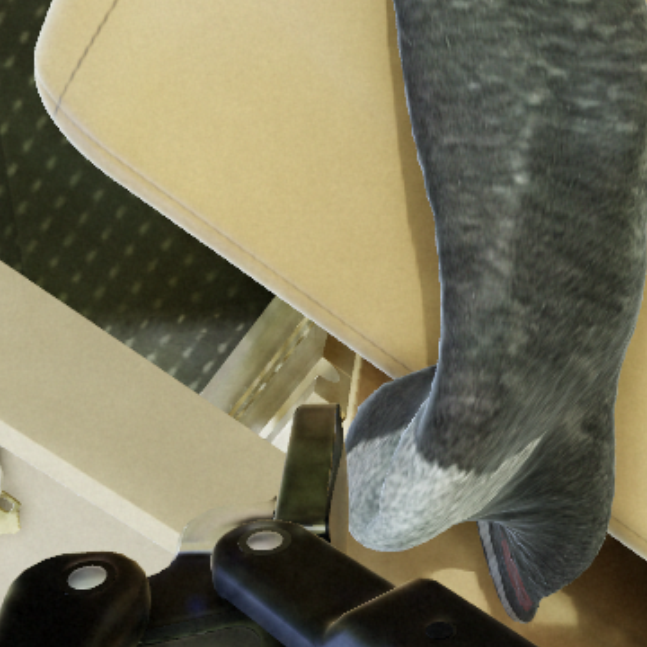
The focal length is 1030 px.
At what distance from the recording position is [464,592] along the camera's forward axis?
0.395 m

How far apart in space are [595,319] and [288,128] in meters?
0.088

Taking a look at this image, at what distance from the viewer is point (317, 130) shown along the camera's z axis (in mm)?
256

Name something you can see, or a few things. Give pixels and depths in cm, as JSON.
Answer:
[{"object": "dark grey sock", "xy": [520, 455], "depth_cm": 23.2}]

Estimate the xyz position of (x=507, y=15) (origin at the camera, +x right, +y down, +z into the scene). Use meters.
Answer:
(0.039, -0.066, 0.221)

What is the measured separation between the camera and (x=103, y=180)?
38.46 inches

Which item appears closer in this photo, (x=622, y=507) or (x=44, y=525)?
(x=622, y=507)

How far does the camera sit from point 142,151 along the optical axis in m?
0.262

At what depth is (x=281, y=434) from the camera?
0.475 metres

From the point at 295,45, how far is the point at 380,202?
42 mm

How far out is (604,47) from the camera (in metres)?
0.235

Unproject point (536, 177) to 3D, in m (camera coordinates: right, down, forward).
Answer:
(0.045, -0.031, 0.216)

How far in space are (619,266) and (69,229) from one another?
82.1cm

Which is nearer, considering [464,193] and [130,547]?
[464,193]

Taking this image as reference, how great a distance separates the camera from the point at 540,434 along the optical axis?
0.771ft

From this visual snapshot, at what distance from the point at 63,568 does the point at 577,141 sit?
15.9 cm

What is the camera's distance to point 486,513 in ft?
0.816
